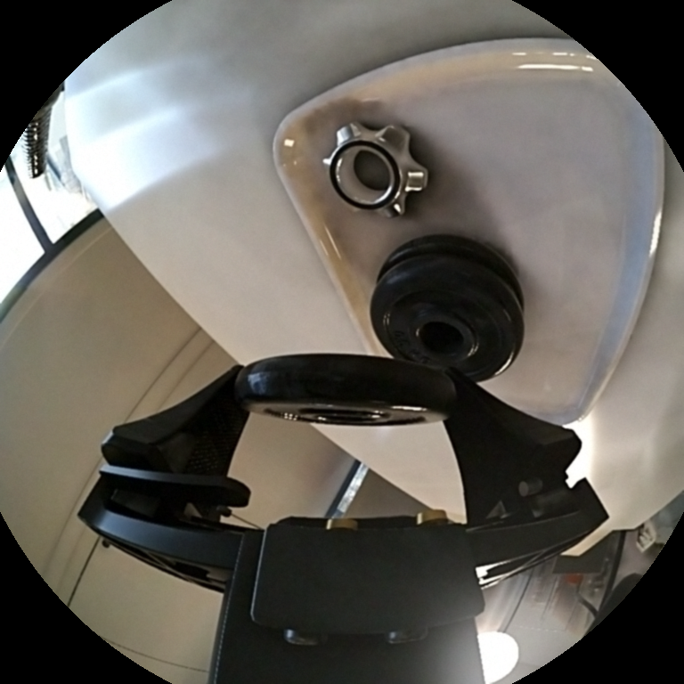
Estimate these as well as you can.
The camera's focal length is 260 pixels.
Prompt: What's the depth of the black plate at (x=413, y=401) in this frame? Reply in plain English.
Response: The black plate at (x=413, y=401) has a depth from the camera of 71mm.

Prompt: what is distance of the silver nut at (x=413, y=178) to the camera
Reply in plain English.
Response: From the look of it, the silver nut at (x=413, y=178) is 100mm from the camera.

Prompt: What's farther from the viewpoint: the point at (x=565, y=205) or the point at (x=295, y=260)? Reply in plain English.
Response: Of the point at (x=565, y=205) and the point at (x=295, y=260), the more remote from the camera is the point at (x=295, y=260).

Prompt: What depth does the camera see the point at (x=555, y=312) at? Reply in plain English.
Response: The camera is separated from the point at (x=555, y=312) by 116mm.

